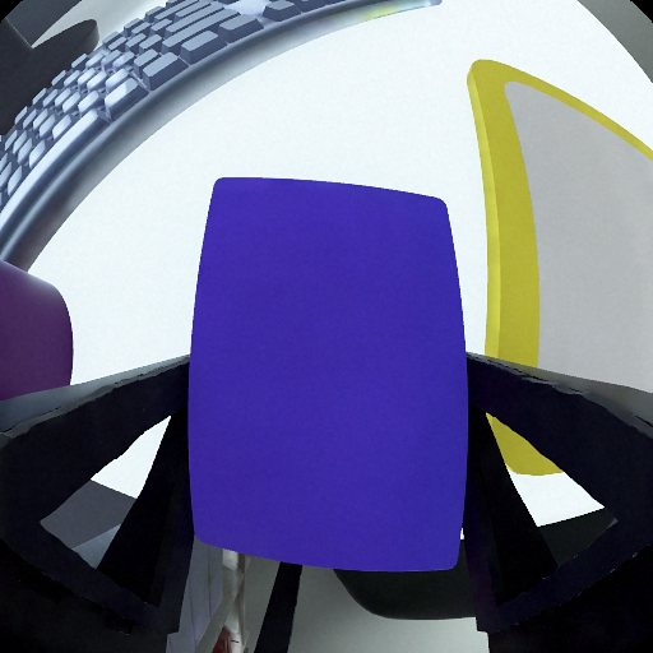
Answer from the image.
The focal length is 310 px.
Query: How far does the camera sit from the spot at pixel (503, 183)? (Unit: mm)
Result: 95 mm
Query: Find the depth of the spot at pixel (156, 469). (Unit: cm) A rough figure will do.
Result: 6 cm
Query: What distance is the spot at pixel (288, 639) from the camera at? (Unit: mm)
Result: 342 mm
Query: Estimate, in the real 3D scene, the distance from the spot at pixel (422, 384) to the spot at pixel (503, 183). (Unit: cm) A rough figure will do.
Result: 9 cm
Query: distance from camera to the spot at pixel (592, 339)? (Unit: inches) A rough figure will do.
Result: 3 in
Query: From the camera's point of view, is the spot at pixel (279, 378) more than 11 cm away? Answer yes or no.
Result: no
